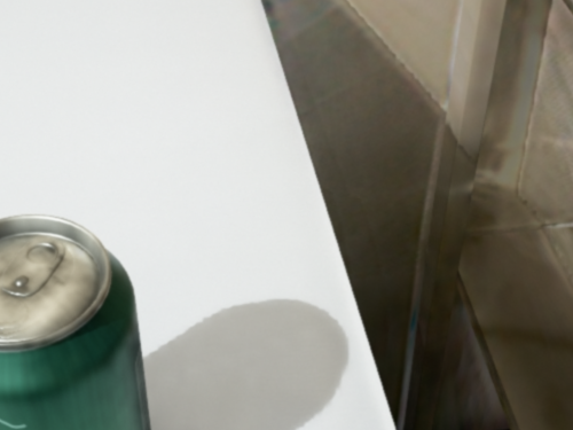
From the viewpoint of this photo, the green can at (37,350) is 282 mm away.
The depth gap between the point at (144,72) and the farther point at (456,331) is 734 mm.
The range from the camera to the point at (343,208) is 1115 mm.
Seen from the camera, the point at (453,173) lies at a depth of 1019 mm.
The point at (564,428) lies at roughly 969 mm from the camera.
